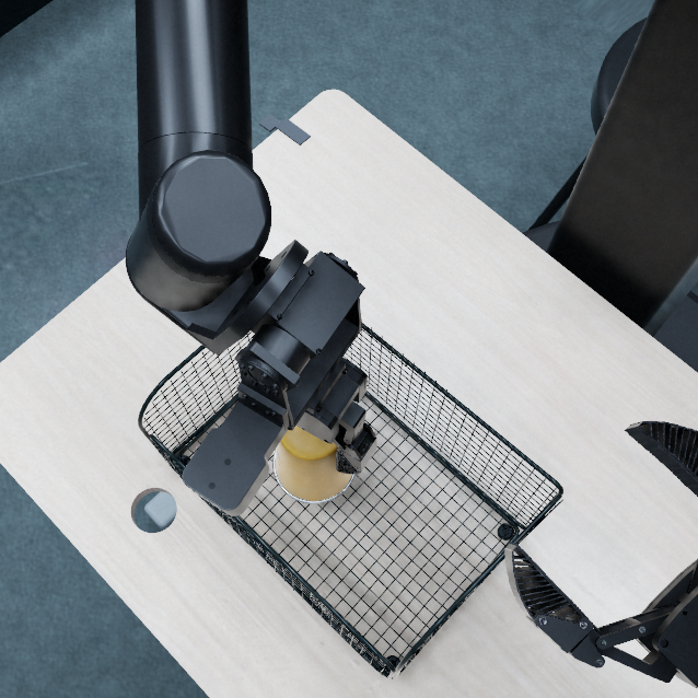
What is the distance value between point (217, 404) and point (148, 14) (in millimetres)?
441

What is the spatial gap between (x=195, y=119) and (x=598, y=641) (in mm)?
410

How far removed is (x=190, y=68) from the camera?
0.557 m

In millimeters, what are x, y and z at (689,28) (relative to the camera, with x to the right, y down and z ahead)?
(263, -246, 729)

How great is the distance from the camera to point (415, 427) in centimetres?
92.5

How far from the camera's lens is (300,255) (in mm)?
570

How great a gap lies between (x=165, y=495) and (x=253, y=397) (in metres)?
0.940

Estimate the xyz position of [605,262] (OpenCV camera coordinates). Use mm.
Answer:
(283, -95, 1013)

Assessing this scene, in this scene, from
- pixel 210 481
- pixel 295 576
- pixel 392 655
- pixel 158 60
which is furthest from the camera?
pixel 392 655

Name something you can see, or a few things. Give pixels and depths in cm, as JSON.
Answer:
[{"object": "black wire basket", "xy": [395, 664], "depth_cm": 83.5}]

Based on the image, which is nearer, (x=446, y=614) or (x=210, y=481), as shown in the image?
(x=210, y=481)

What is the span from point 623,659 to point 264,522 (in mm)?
425

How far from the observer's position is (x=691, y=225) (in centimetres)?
87.3

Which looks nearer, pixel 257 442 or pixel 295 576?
pixel 257 442

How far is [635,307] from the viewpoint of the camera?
1029 mm

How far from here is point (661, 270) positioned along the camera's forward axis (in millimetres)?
951

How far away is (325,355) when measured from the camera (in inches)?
25.63

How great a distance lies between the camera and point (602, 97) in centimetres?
136.2
